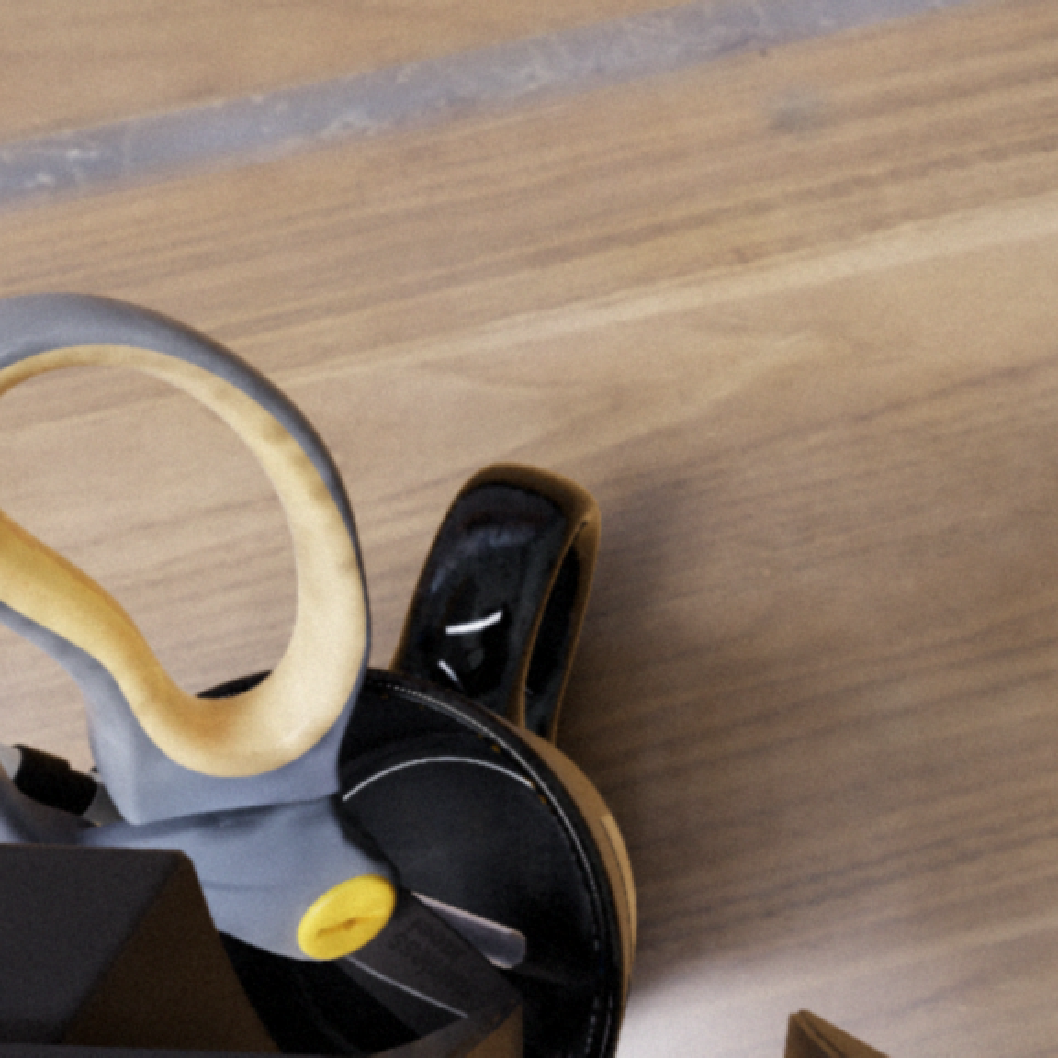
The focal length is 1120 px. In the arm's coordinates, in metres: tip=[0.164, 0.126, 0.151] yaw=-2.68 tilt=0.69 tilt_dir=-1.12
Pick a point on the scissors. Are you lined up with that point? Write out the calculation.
Scissors: pixel (291, 871)
Where the gripper would land if it went straight down: (655, 931)
Offset right in the image ≈ -0.054 m
Offset up in the image ≈ 0.019 m
Image right, in the arm's axes = (cos(yaw), sin(yaw)) = (cos(-2.68), sin(-2.68)) = (-0.895, -0.445)
Image up, in the arm's axes = (-sin(yaw), cos(yaw)) = (0.445, -0.895)
Move = offset right × image right + offset up × image up = -0.054 × (-0.895, -0.445) + 0.019 × (0.445, -0.895) = (0.057, 0.007) m
Goal = tip + move = (0.164, 0.126) + (0.057, 0.007) = (0.221, 0.133) m
Distance to move = √(0.057² + 0.007²) = 0.057 m
Lined up (within 0.02 m)? 0.057 ≥ 0.02, so no
